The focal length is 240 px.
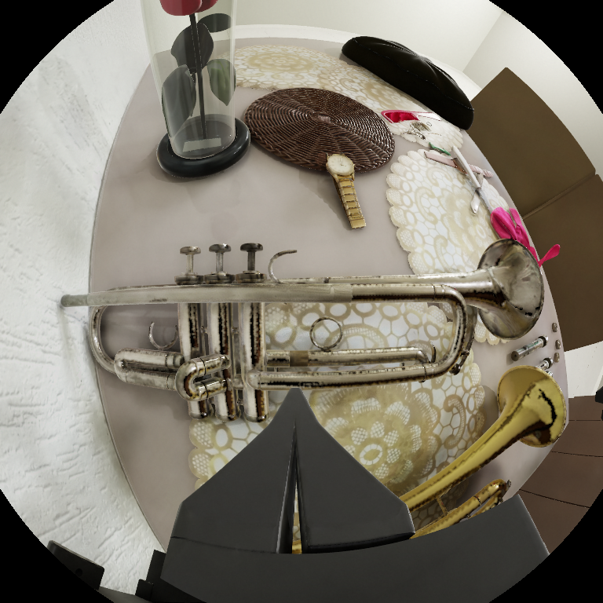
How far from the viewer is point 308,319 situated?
237 mm

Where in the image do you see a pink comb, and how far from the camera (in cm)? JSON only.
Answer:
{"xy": [403, 118], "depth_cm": 36.9}

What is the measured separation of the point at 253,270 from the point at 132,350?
0.13m

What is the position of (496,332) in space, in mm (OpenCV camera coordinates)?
(243, 39, 235)

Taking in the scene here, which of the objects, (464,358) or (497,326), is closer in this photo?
(464,358)

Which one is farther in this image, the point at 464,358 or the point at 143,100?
the point at 143,100

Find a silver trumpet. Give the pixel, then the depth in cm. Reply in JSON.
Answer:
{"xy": [517, 310], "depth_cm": 19.0}

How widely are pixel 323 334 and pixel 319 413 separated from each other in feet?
0.25

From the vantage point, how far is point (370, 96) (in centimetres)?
37.8

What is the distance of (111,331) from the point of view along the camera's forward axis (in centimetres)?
20.2

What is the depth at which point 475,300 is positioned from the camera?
0.677ft

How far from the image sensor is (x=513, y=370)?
216 millimetres

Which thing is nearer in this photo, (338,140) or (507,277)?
(507,277)

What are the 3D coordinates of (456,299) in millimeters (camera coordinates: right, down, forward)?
(124, -2, 168)

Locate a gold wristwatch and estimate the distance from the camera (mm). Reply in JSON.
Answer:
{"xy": [338, 168], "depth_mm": 264}

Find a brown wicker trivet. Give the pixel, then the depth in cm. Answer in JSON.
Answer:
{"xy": [307, 113], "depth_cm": 31.6}

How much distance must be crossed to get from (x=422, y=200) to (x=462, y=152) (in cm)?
26.2

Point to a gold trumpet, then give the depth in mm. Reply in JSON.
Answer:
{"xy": [520, 392], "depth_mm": 192}

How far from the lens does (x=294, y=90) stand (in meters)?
0.33

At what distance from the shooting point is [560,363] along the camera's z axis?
29.7 cm

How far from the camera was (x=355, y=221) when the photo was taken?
0.27m

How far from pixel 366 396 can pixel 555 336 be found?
47.6cm
